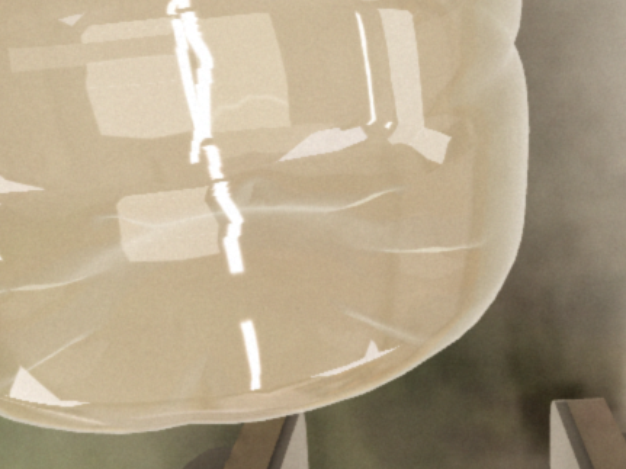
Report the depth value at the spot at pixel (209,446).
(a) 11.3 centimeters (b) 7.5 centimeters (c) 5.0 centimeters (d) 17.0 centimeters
d

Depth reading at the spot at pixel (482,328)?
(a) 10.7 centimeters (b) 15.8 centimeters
b

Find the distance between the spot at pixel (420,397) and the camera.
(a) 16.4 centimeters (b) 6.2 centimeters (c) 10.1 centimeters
a

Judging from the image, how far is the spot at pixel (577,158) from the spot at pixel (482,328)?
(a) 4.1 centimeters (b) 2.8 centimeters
b

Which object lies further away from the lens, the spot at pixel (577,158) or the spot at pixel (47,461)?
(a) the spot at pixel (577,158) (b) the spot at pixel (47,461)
b

